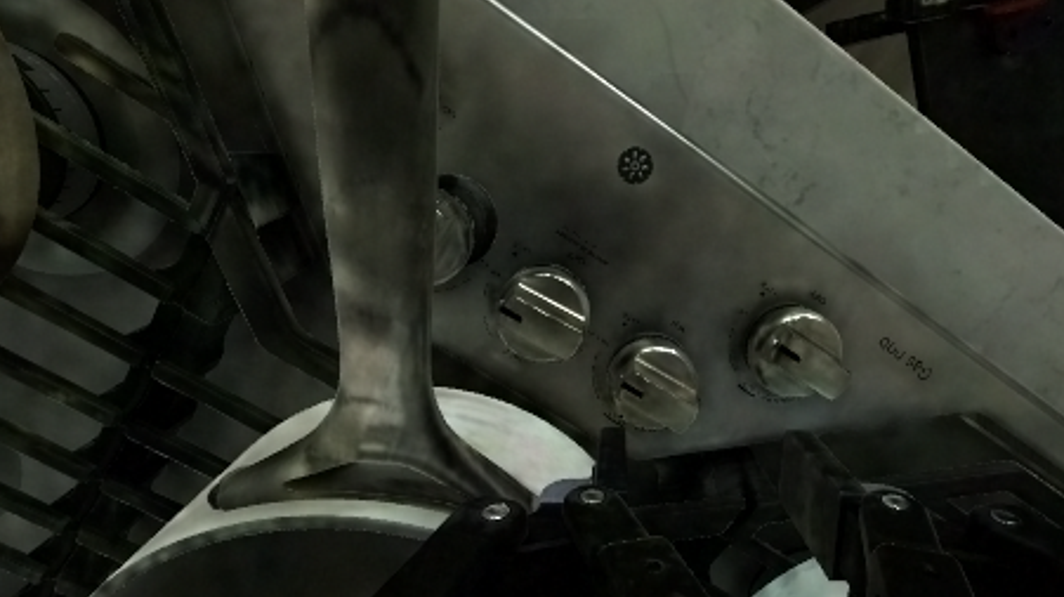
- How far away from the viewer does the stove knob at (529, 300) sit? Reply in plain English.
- Estimated at 25.2 cm.
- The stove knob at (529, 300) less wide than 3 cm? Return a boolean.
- false
